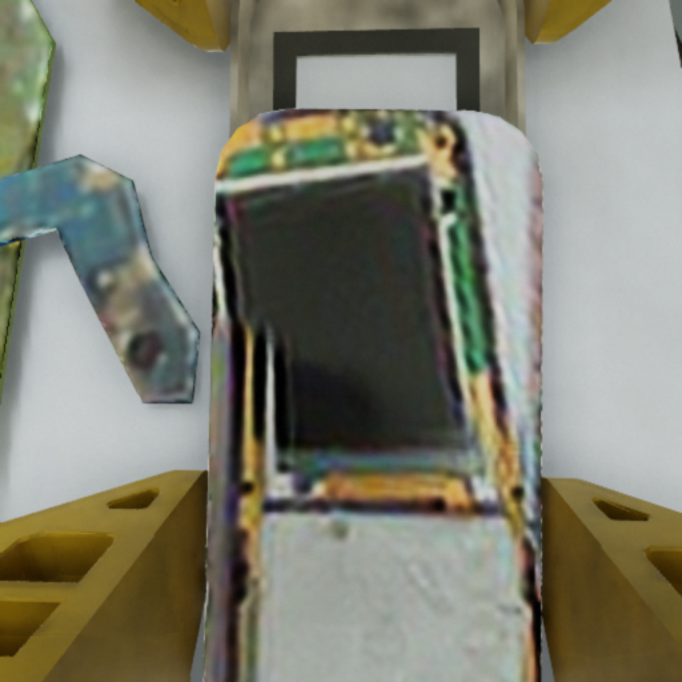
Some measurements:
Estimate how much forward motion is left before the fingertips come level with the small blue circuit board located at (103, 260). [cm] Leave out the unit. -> 2.8
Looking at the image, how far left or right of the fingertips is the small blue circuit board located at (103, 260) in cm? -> left 4.6
